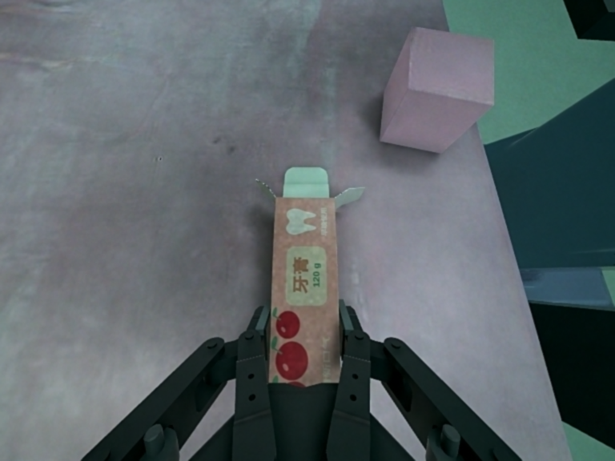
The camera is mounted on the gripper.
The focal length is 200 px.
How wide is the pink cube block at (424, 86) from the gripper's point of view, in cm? 9.7 cm
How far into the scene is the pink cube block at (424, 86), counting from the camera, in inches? 6.2 in
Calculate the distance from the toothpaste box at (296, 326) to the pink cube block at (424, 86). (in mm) 206 mm
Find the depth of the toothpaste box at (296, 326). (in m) 0.130 m
